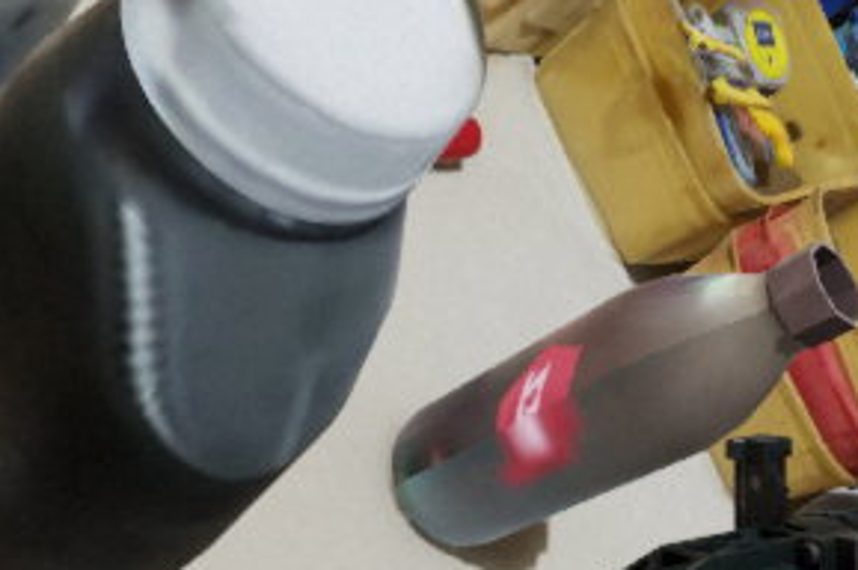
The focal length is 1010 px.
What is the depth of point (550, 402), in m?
0.36
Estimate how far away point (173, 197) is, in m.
0.13
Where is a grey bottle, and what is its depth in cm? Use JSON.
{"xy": [660, 360], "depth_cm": 32.9}
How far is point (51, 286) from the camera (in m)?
0.14
